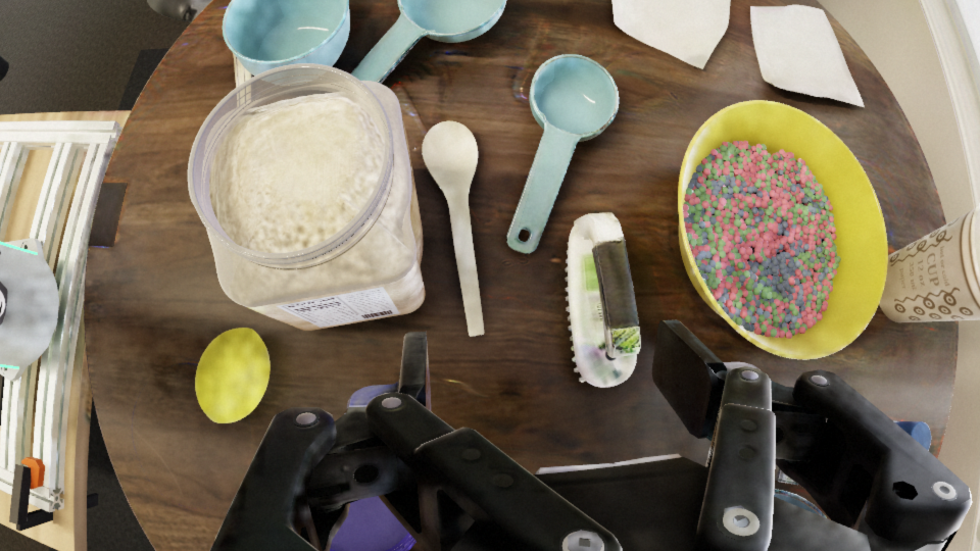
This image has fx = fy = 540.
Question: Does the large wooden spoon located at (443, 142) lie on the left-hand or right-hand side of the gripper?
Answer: Left, judging by the image.

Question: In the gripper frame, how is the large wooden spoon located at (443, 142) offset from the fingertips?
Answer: Move 2.8 cm left, 4.6 cm up and 22.2 cm forward.

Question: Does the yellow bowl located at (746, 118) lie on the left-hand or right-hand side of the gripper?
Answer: Right, judging by the image.

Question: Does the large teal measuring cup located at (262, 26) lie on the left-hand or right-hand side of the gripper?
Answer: Left, judging by the image.

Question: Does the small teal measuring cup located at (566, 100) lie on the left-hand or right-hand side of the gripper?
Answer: Right, judging by the image.

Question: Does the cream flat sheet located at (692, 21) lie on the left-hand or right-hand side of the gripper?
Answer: Right, judging by the image.

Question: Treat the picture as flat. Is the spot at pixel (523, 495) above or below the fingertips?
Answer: In the picture, the spot at pixel (523, 495) is below the fingertips.

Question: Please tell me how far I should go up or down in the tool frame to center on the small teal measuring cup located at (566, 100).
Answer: The gripper's vertical error to the small teal measuring cup located at (566, 100), expressed in its own frame, is 7.7 cm up.

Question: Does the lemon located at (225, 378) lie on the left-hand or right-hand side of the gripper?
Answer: Left, judging by the image.

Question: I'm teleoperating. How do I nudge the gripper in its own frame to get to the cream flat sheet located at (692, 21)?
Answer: In the end effector's frame, the offset from the fingertips to the cream flat sheet located at (692, 21) is 18.7 cm right, 15.5 cm up and 28.8 cm forward.

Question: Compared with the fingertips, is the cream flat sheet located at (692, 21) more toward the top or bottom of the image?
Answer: The cream flat sheet located at (692, 21) is closer to the top edge than the fingertips.

